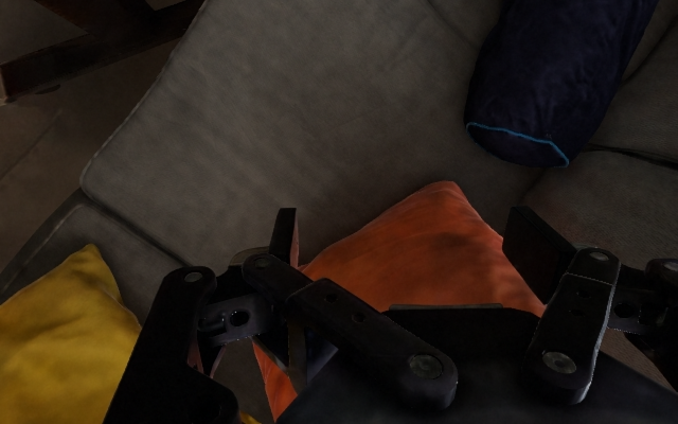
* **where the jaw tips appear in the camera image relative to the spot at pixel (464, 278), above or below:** above
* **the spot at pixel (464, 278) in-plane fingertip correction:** right by 117 mm, then down by 173 mm
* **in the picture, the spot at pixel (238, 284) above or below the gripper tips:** below
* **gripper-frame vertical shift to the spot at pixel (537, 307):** down by 176 mm
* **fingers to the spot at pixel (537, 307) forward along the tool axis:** 146 mm
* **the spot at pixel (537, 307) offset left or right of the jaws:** right by 174 mm
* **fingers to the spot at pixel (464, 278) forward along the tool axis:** 194 mm
